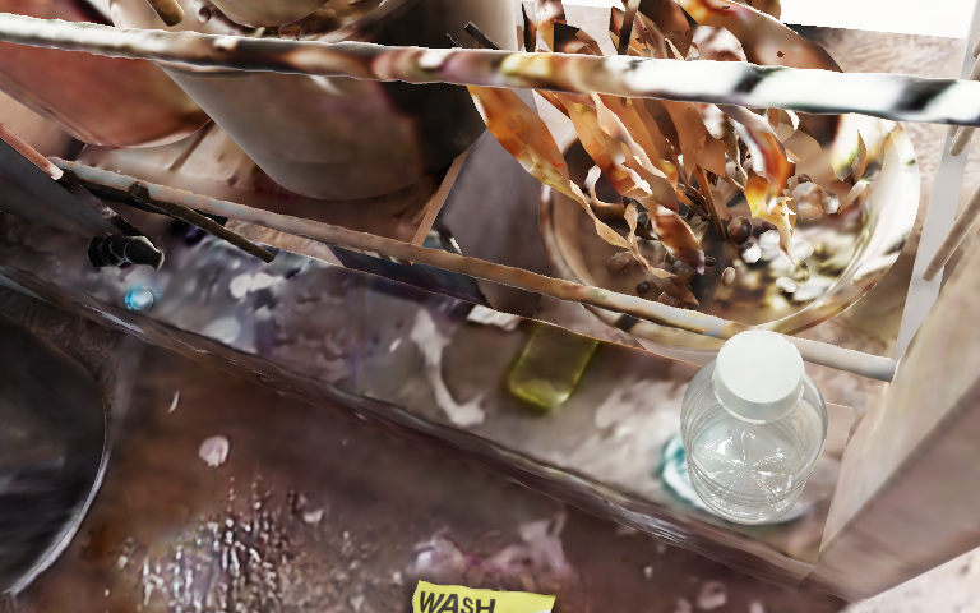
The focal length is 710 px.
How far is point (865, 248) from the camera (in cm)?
39.7
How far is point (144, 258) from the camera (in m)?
0.520
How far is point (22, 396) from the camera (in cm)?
57.4
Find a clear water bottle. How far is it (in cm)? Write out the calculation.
Pixel: (758, 466)
Edge pixels: (681, 434), (822, 454)
Apparent span = √((822 − 681)² + (454 − 434)²) = 142 px
Real span ≈ 5.7 cm
Depth = focal length × real span ÷ apparent span = 710 × 5.7 ÷ 142 = 28.5 cm
